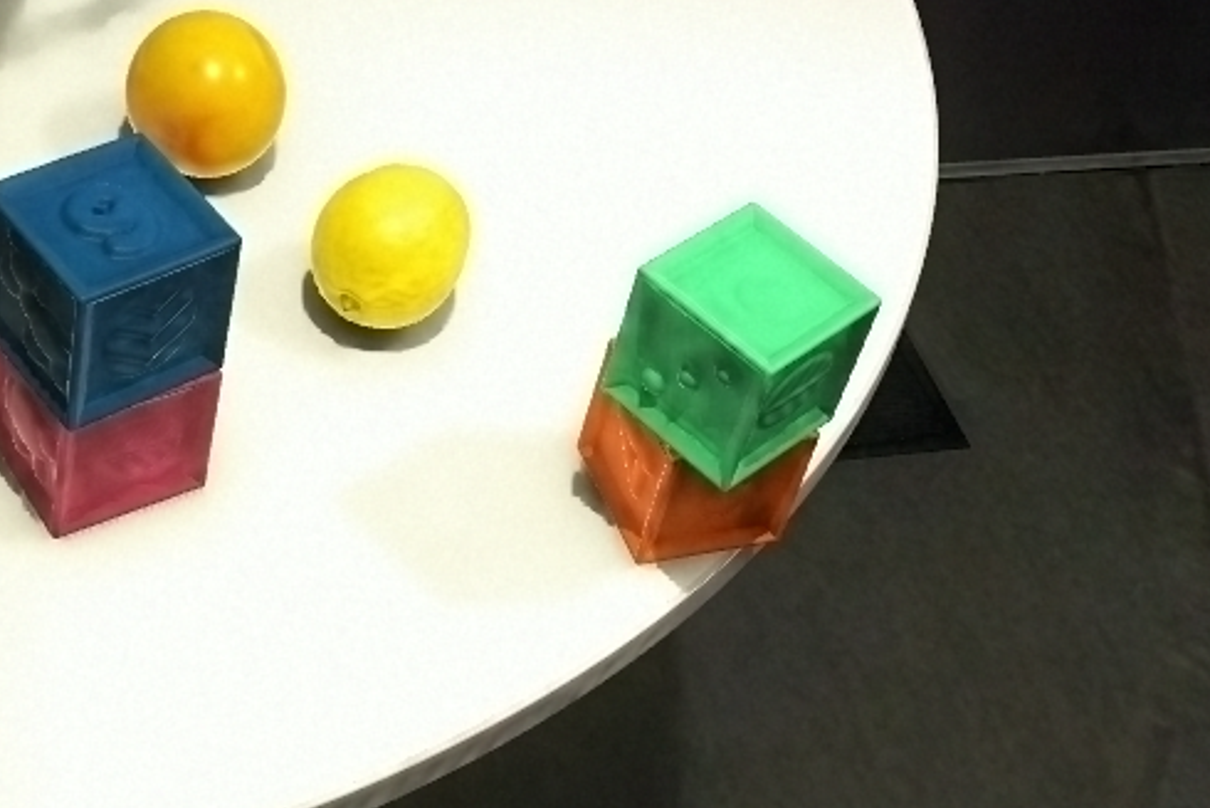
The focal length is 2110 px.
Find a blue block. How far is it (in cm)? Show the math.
Position in the image: (62, 238)
Edges: (58, 158), (158, 394)
Size in pixels = √((158 - 58)² + (394 - 158)²) = 256 px
Actual size ≈ 7.5 cm
Distance from the camera = focal length × actual size / size in pixels = 2110 × 7.5 / 256 = 61.8 cm
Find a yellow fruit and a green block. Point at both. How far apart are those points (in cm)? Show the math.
Yellow fruit: at (423, 221), depth ≈ 71.4 cm
Green block: at (729, 359), depth ≈ 62.0 cm
Difference in the image plane ≈ 10.4 cm
Depth difference = 71.4 - 62.0 = 9.4 cm
Distance = √(difference in the image plane² + depth difference²) = √(10.4² + 9.4²) = 14.0 cm
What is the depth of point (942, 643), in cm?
169.7
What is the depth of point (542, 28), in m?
0.90
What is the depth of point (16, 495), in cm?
66.0
